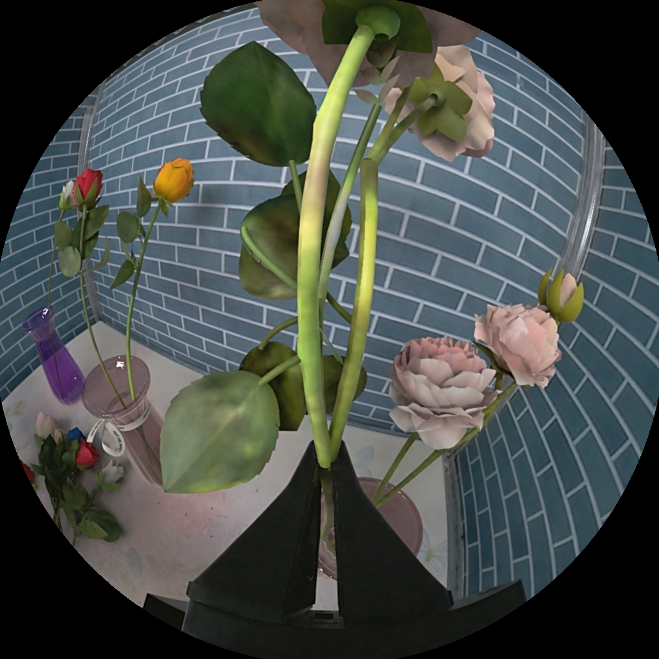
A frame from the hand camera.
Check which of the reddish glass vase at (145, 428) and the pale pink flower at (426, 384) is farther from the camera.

reddish glass vase

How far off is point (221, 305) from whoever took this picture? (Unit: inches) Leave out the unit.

16.4

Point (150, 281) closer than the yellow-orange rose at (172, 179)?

no

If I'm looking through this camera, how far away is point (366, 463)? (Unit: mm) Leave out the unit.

393

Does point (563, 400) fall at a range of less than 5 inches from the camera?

no

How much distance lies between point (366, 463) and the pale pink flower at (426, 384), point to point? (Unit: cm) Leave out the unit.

36.3

